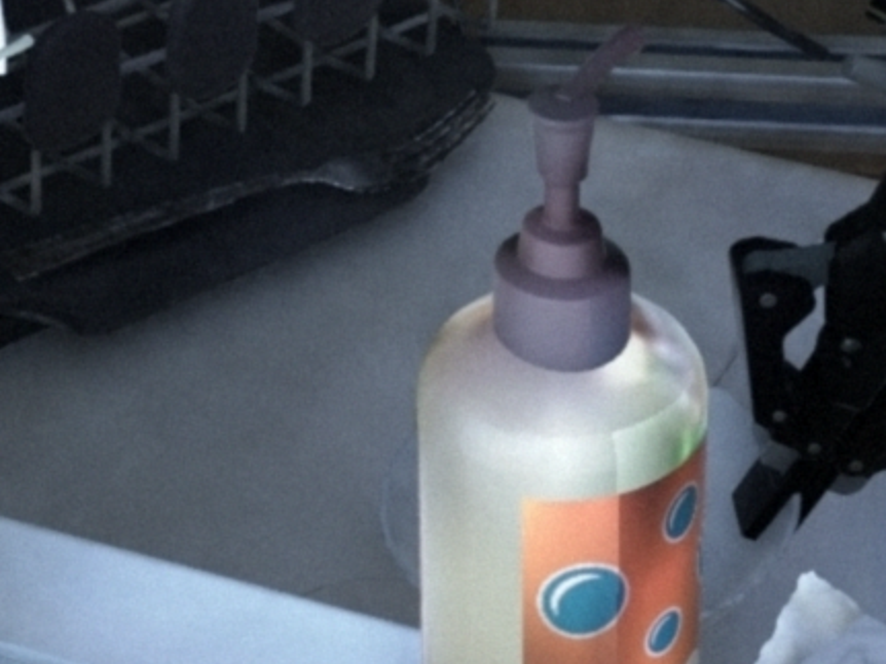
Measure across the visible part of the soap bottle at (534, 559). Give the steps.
Physical size ≈ 6.0 cm
Opposite edges: (419, 555), (702, 565)
Size in pixels = sqrt((702 - 419)^2 + (565 - 555)^2) = 283 px
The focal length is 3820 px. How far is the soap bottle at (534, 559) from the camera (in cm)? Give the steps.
Distance = focal length * physical size / size in pixels = 3820 * 6.0 / 283 = 81.0 cm
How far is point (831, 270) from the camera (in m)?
1.188
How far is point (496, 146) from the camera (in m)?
1.559
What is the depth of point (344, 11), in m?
1.456
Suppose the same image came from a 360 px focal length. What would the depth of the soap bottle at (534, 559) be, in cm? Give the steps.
Distance = focal length * physical size / size in pixels = 360 * 6.0 / 283 = 7.6 cm
